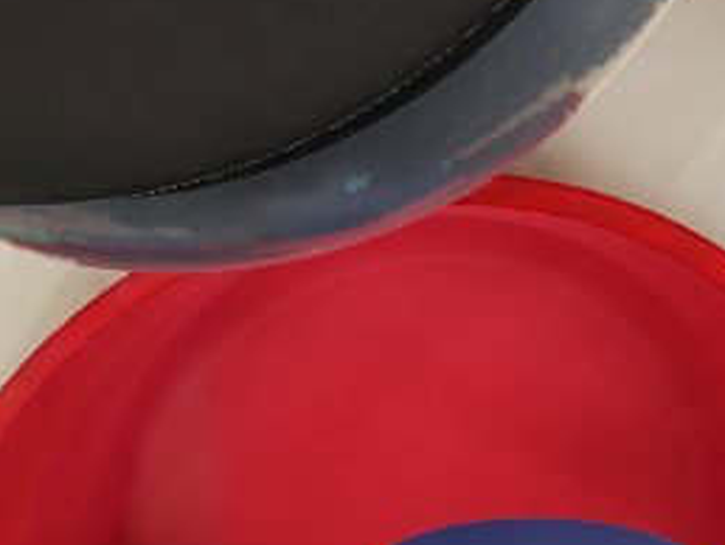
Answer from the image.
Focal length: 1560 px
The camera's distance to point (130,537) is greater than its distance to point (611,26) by seven inches.
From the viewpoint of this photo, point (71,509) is eleven inches away.
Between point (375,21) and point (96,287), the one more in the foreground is point (375,21).
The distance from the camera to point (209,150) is three inches.
